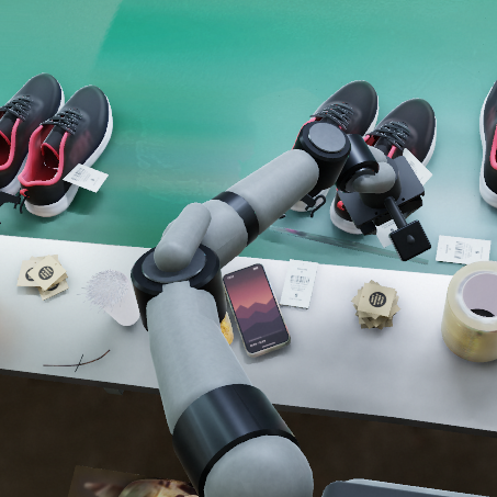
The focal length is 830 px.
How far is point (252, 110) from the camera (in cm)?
148.6
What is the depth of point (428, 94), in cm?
144.2
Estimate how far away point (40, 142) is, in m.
1.460
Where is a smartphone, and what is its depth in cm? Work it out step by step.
Position in the image: (249, 316)
Endpoints: (234, 317), (277, 302)
Size in pixels = √((277 − 234)² + (317 − 302)²) = 46 px
True size ≈ 7.0 cm
Distance from the camera = focal length × true size / size in pixels = 830 × 7.0 / 46 = 126.3 cm
